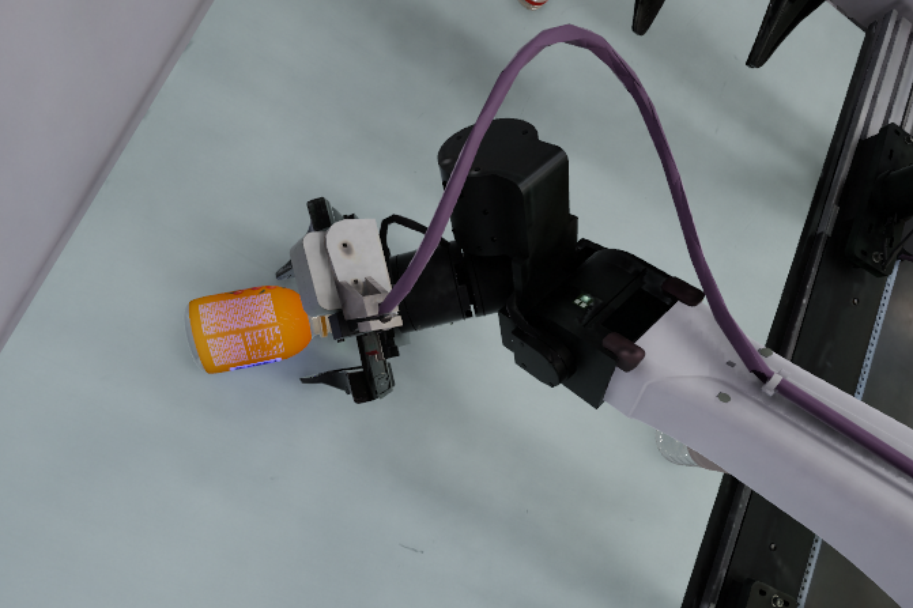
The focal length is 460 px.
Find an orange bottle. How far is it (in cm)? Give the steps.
Pixel: (275, 314)
Opposite edges: (251, 288), (265, 364)
Size in the image = sqrt((265 - 251)**2 + (364 - 288)**2) = 77 px
Real size ~ 6.4 cm
Distance = focal length * real size / size in the image = 460 * 6.4 / 77 = 38.2 cm
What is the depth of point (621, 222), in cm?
52.1
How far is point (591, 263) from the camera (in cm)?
27.8
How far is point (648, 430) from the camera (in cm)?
51.2
